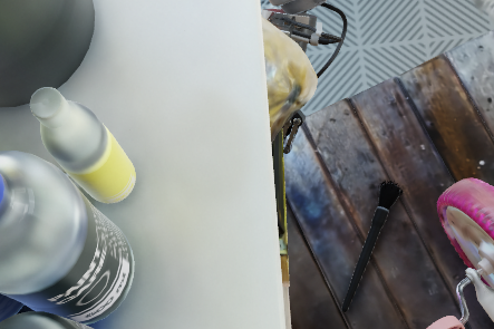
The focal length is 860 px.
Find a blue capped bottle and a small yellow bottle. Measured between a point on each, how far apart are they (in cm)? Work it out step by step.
Blue capped bottle: pixel (86, 270), depth ≈ 53.8 cm
Small yellow bottle: pixel (91, 164), depth ≈ 57.2 cm
Difference in the image plane ≈ 7.0 cm
Depth difference = 57.2 − 53.8 = 3.4 cm
Distance = √(difference in the image plane² + depth difference²) = √(7.0² + 3.4²) = 7.8 cm
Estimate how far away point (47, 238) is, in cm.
47.8
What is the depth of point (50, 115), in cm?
50.7
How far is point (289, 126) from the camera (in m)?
1.203
